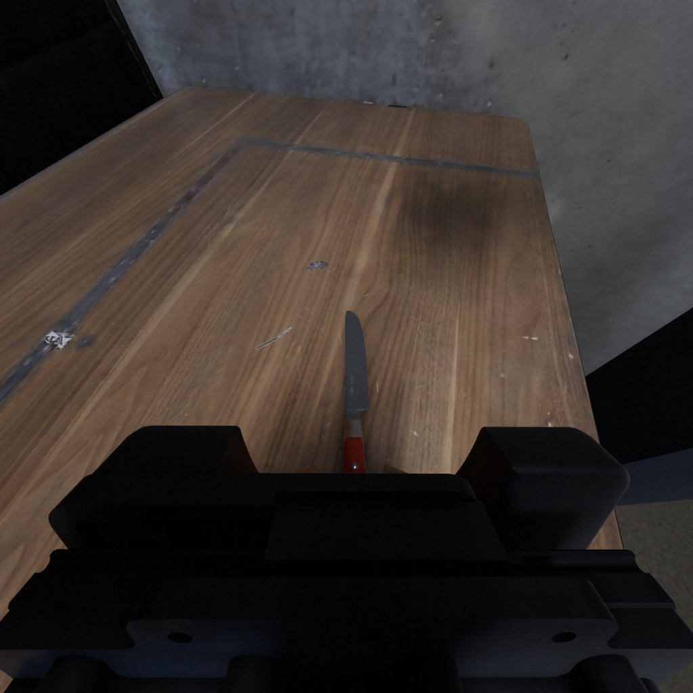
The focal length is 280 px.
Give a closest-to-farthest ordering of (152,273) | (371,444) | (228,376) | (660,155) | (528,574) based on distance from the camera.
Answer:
(528,574), (371,444), (228,376), (152,273), (660,155)

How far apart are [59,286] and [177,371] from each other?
18.8cm

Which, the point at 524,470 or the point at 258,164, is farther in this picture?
the point at 258,164

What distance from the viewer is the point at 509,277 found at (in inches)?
12.18

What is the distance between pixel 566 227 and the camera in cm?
68.5

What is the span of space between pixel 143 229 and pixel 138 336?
6.77 inches

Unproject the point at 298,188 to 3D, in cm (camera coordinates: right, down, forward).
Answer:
(-6.9, -22.6, 40.7)

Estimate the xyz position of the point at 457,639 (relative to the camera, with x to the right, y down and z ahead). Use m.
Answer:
(0.012, 0.031, 0.030)

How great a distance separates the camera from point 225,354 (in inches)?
10.05

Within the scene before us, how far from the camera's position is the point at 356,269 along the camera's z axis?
0.316m

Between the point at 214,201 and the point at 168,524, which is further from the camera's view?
the point at 214,201

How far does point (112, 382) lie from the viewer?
240 millimetres

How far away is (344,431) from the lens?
210mm

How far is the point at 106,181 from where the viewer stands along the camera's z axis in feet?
1.364

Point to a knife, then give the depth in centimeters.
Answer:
(355, 355), 25.0 centimeters

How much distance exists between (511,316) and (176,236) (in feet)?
1.284

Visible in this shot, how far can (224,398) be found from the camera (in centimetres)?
23.2

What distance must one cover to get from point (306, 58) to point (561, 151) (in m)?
0.539
